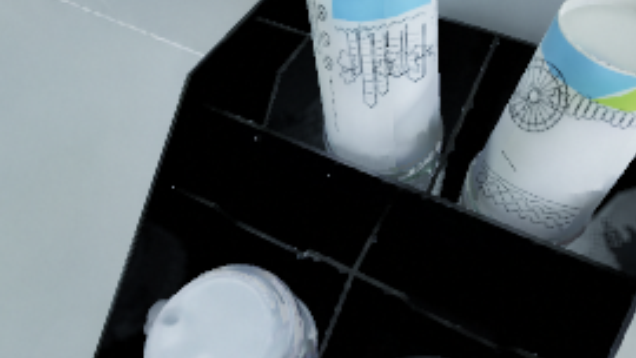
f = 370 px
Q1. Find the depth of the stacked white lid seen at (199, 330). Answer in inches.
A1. Close to 9.2 inches.

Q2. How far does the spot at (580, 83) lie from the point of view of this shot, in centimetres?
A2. I'd say 12.2 centimetres.

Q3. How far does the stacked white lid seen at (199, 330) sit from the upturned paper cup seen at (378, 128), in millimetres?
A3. My estimate is 156 millimetres.

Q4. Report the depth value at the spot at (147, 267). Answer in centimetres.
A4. It's about 26.0 centimetres away.

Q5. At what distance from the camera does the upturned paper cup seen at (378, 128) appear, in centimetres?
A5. Its depth is about 20.1 centimetres.

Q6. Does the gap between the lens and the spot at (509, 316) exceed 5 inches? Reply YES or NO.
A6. YES

